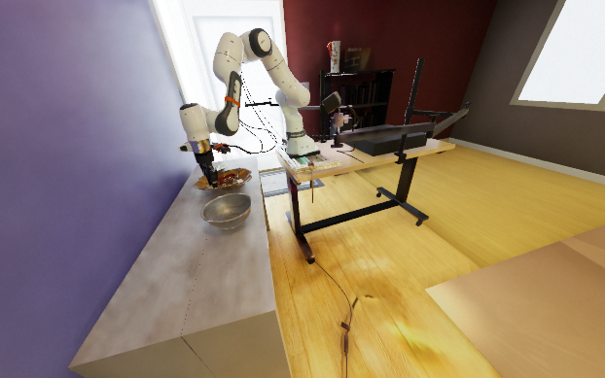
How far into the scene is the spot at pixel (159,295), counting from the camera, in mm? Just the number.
508
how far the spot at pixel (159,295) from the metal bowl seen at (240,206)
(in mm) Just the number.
402
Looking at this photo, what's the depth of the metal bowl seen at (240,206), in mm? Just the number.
817
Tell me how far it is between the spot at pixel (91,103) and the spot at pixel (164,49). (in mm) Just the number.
1036
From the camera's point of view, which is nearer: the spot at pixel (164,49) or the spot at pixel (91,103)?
spot at pixel (91,103)
